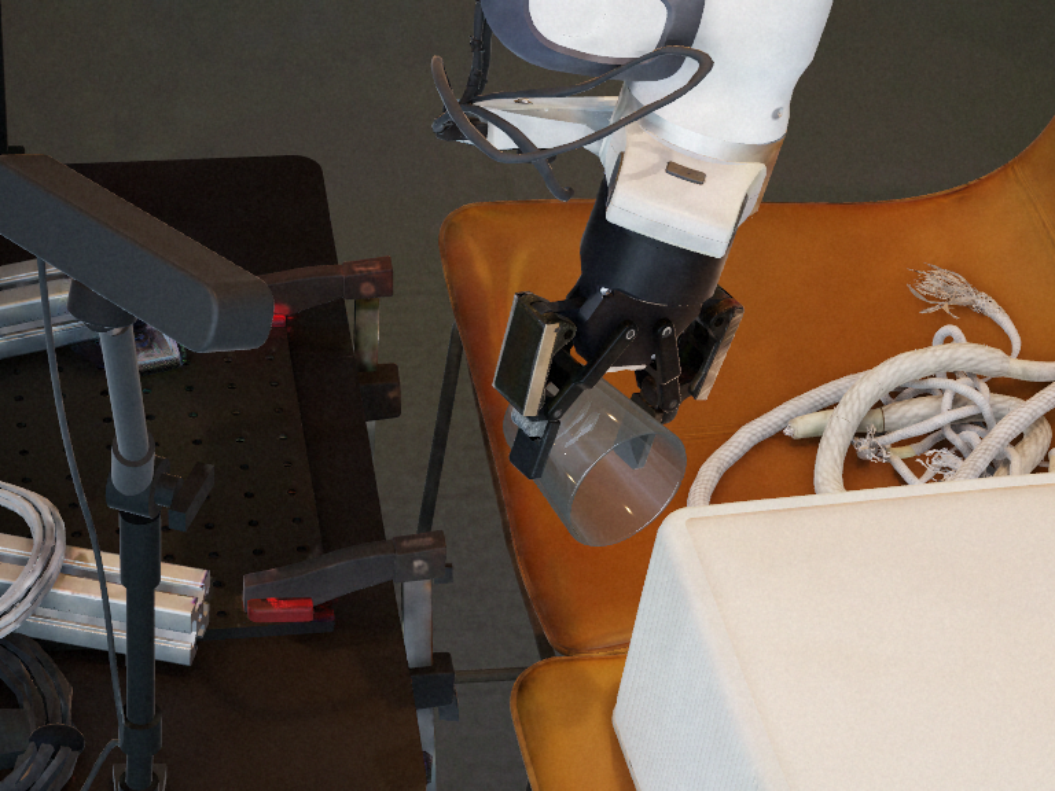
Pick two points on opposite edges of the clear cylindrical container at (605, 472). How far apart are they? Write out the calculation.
Physical size ≈ 7.4 cm
Edges: (564, 524), (651, 415)
Apparent size = √((651 - 564)² + (524 - 415)²) = 139 px
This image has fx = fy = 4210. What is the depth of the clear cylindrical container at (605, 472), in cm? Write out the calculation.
Distance = focal length × physical size / apparent size = 4210 × 7.4 / 139 = 224.1 cm
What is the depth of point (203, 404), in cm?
252.2
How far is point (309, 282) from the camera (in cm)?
257.2
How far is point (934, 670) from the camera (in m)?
2.302
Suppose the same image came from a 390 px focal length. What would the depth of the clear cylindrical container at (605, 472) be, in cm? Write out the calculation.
Distance = focal length × physical size / apparent size = 390 × 7.4 / 139 = 20.8 cm
